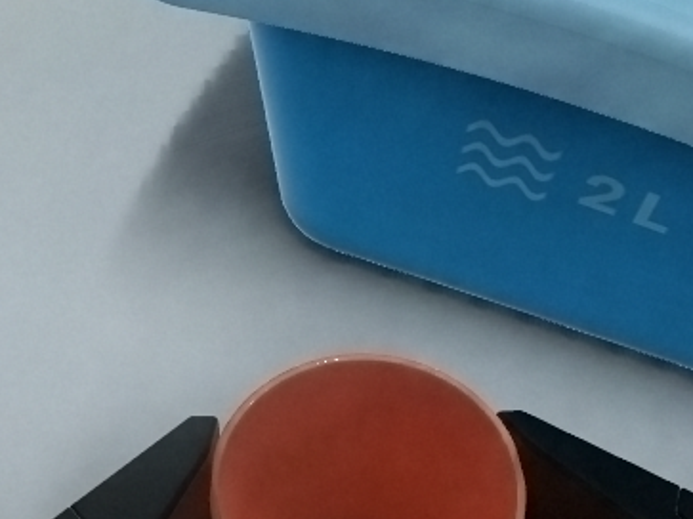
Between point 266,390 and point 163,487, the one that lies farther from the camera is point 266,390.
Seen from the camera, the orange cup at pixel 384,502 lies at a depth of one hundred twenty-eight millimetres.
Weighing point 161,432 against point 96,88 for camera distance, the nearer is point 161,432.
Between point 558,155 and point 222,208, the one that comes first in depth is point 558,155.
Point 140,294 is at a depth of one hundred eighty-three millimetres.
The vector from point 161,432 to the orange cup at pixel 384,502 has a length of fifty-seven millimetres.
